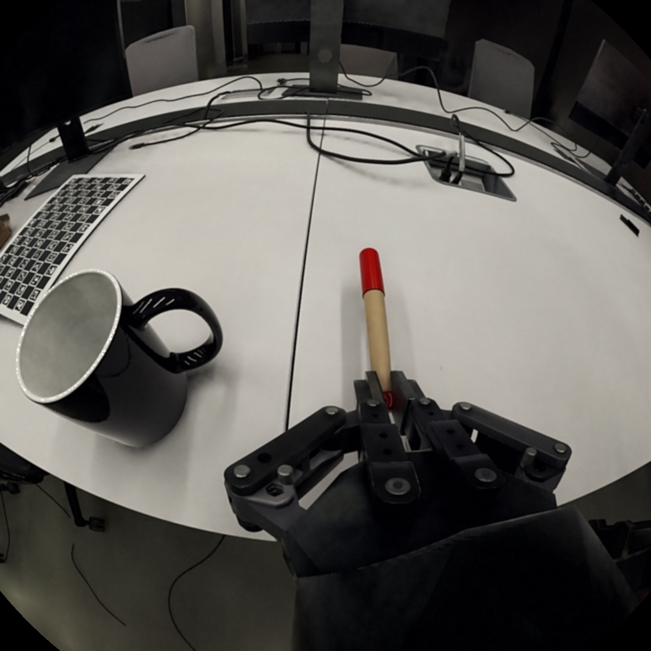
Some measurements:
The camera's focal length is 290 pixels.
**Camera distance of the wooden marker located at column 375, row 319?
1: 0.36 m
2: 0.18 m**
2

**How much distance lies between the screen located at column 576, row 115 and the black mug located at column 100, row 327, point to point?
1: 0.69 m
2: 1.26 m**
2

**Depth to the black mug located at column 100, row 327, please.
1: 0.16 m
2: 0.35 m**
1

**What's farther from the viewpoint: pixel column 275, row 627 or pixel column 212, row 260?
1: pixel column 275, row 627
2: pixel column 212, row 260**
1

